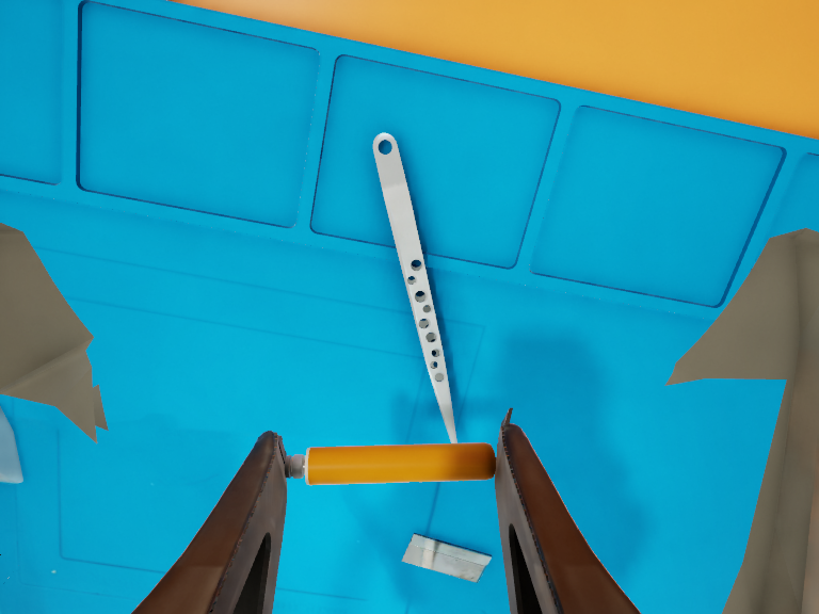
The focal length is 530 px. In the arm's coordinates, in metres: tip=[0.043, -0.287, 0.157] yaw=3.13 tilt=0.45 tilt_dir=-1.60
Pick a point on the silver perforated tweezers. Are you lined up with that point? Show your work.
Silver perforated tweezers: pixel (392, 162)
Spot straight below the gripper: (395, 308)
Error right in the image ≈ -0.001 m
Error up in the image ≈ 0.056 m
Image right, in the arm's axes = (cos(yaw), sin(yaw)) = (cos(3.13), sin(3.13)) = (-1.000, 0.012)
Image up, in the arm's axes = (-sin(yaw), cos(yaw)) = (-0.012, -1.000)
Move = error right · image right + error up · image up = -0.001 · (-1.000, 0.012) + 0.056 · (-0.012, -1.000) = (0.000, -0.056) m
New position = tip + move = (0.043, -0.287) + (0.000, -0.056) = (0.043, -0.343) m
Distance to move = √(0.000² + (-0.056)²) = 0.056 m
Lined up (within 0.02 m)? 0.056 ≥ 0.02, so no
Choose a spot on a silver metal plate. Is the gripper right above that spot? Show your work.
Silver metal plate: pixel (429, 547)
Spot straight below the gripper: (395, 308)
Error right in the image ≈ 0.014 m
Error up in the image ≈ -0.117 m
Image right, in the arm's axes = (cos(yaw), sin(yaw)) = (cos(3.13), sin(3.13)) = (-1.000, 0.012)
Image up, in the arm's axes = (-sin(yaw), cos(yaw)) = (-0.012, -1.000)
Move = error right · image right + error up · image up = 0.014 · (-1.000, 0.012) + (-0.117) · (-0.012, -1.000) = (-0.013, 0.117) m
New position = tip + move = (0.043, -0.287) + (-0.013, 0.117) = (0.030, -0.170) m
Distance to move = √((-0.013)² + 0.117²) = 0.118 m
Lined up (within 0.02 m)? 0.118 ≥ 0.02, so no
